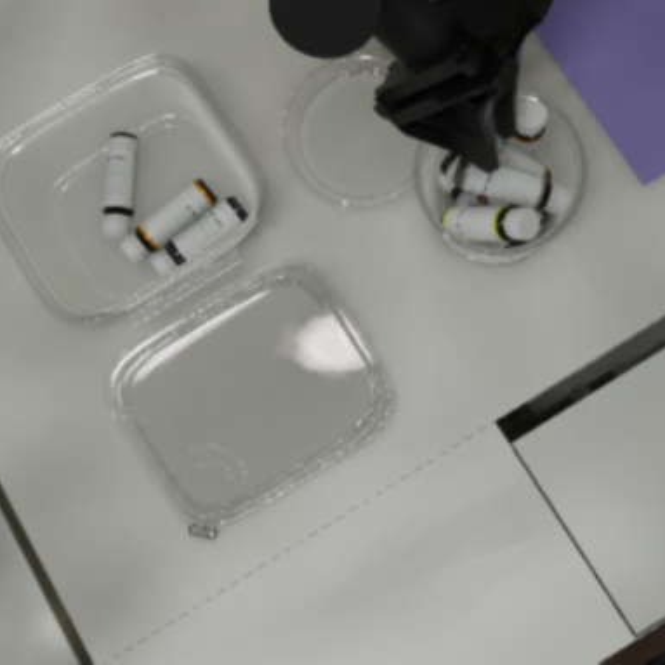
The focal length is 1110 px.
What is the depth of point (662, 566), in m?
0.751
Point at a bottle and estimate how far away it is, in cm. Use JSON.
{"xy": [188, 212], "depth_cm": 81.6}
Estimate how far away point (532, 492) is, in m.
0.771
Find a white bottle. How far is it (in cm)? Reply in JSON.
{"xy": [466, 221], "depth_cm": 76.9}
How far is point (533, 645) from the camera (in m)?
0.750
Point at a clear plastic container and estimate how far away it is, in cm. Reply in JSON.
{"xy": [264, 337], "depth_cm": 78.2}
